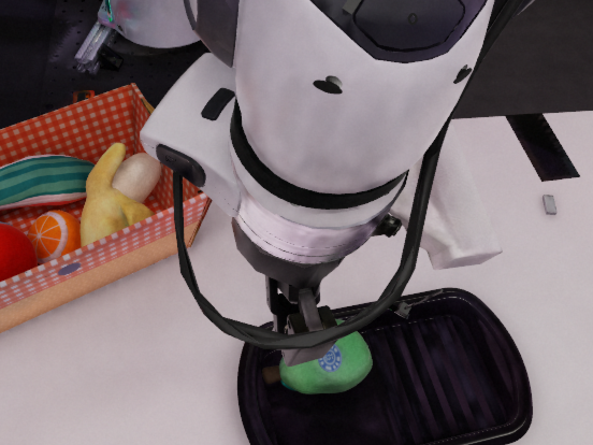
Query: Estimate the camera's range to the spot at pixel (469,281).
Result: 68.7 cm.
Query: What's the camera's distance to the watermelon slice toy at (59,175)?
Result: 65.5 cm.
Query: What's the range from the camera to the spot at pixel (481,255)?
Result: 36.0 cm.
